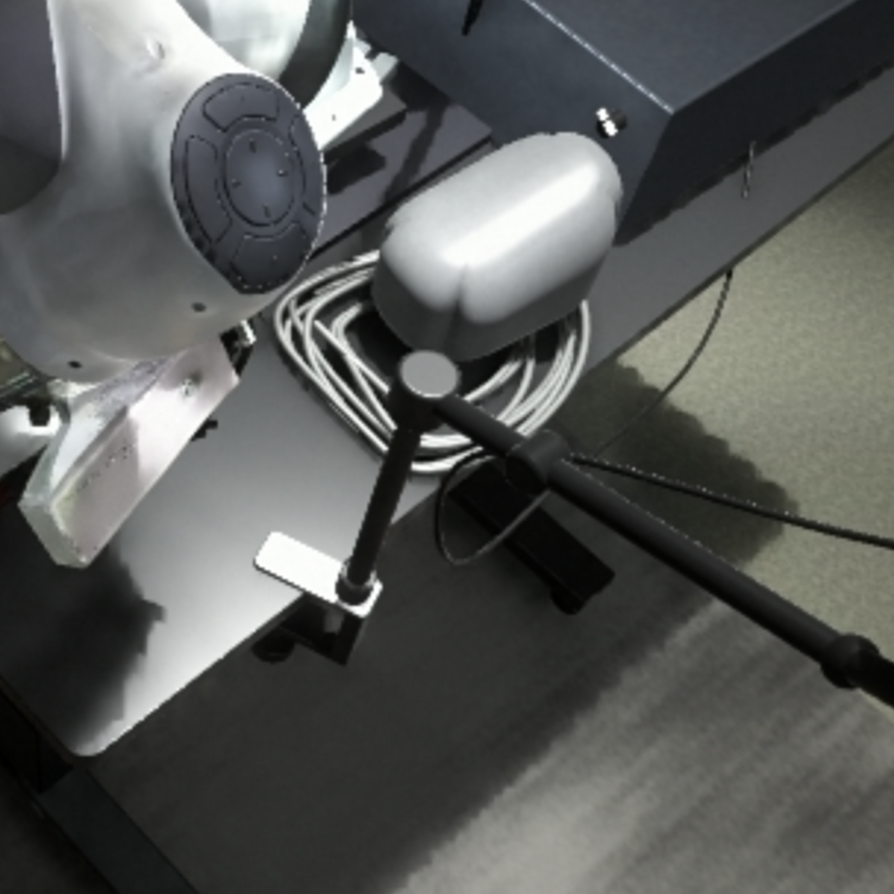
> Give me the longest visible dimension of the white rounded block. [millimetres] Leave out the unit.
168
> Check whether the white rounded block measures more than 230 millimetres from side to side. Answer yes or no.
no
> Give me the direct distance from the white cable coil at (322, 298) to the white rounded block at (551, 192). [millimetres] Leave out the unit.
165
